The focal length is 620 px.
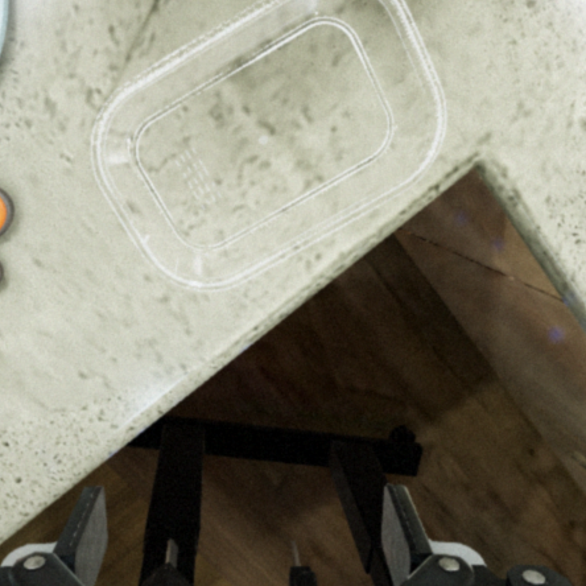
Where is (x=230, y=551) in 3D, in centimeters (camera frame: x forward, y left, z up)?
(143.8, 15.2, -62.3)

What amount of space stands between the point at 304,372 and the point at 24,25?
1053 millimetres

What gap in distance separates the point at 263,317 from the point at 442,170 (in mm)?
157

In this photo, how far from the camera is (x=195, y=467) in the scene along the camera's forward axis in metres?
1.087

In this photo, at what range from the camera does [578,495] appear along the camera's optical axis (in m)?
1.512

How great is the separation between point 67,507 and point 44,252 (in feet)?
3.751

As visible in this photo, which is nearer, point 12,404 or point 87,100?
point 87,100

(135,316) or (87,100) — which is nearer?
(87,100)

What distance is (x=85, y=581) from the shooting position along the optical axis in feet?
0.521

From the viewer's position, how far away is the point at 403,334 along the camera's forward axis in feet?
4.479

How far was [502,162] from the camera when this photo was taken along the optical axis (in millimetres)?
435

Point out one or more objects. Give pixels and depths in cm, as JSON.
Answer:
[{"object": "clear container", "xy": [349, 97], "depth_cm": 41.0}]

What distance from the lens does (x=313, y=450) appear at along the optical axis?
1.301 metres

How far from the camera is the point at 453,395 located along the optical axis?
141.2 cm

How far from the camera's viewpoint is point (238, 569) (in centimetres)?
145.2

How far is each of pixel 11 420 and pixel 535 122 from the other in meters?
0.419

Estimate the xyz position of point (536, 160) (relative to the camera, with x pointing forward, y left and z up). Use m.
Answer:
(0.437, -0.163, 0.088)
